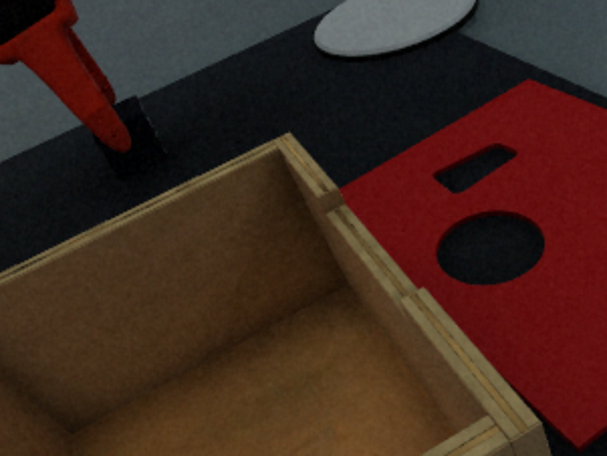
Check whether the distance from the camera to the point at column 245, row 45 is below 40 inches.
yes

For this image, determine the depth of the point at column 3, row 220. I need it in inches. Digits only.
14.5

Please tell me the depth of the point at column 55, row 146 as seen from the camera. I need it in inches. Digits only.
16.8

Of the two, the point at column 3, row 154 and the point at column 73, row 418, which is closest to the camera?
point at column 73, row 418

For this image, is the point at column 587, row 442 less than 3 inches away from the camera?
no

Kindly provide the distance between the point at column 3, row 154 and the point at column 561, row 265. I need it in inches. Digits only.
15.0

